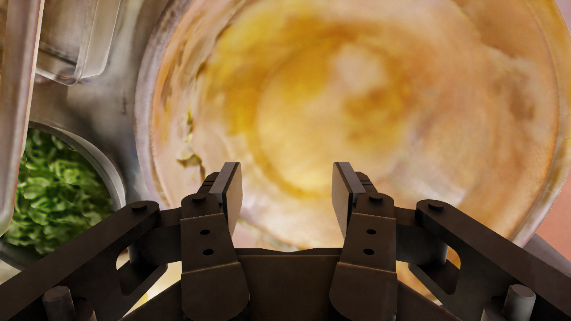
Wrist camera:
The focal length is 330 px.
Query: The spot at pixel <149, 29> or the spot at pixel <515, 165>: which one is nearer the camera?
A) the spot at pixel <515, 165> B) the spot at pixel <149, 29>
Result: A
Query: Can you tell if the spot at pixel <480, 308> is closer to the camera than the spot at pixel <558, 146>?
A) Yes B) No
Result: A
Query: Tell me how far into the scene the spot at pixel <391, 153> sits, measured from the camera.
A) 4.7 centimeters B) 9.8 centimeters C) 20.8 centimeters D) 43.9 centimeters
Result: D
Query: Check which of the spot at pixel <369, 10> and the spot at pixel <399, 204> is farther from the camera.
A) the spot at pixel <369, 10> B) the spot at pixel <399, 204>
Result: B
